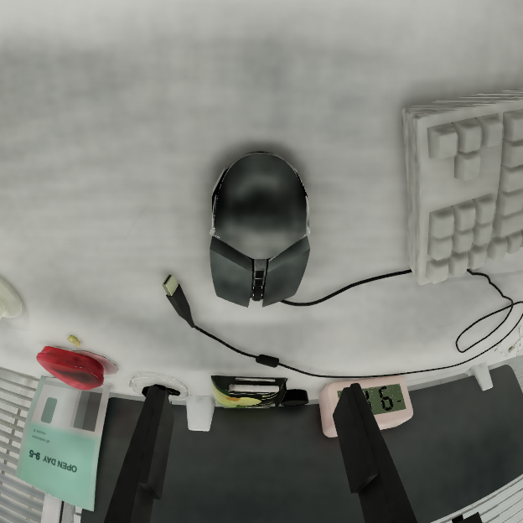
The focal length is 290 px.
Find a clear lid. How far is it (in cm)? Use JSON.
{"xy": [178, 382], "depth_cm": 36.5}
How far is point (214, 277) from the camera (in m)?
0.195
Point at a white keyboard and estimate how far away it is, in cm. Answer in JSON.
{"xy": [512, 193], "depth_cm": 13.9}
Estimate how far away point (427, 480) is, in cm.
27.4
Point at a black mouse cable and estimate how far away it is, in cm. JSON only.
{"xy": [171, 291], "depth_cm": 22.5}
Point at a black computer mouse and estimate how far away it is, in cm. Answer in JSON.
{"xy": [246, 199], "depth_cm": 15.6}
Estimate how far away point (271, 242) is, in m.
0.166
